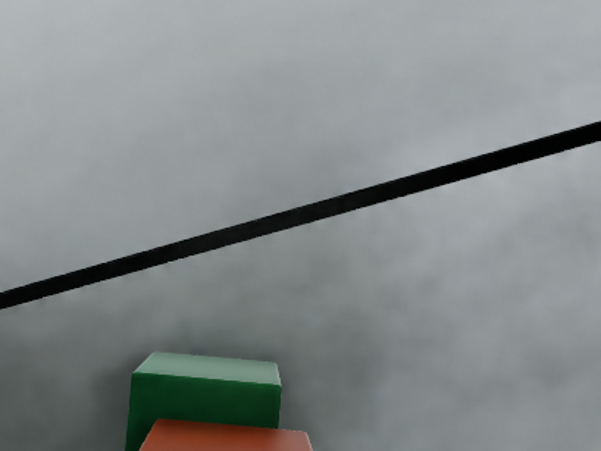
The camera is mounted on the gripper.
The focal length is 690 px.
[request] What's the z-distance of point (x=238, y=78) from the camera? A rough figure will do.
[reply] It's roughly 11 inches from the lens.
[request] Is point (x=234, y=124) at less than 19 inches from the camera? Return a boolean.
[reply] true
[request] Checking: how far is the green cube near (x=224, y=398) from my camera right now? A rough figure will do.
[reply] Roughly 9 inches.
[request] Compute the depth of point (x=371, y=379) in camera coordinates. A rough figure will do.
[reply] It's roughly 11 inches from the lens.
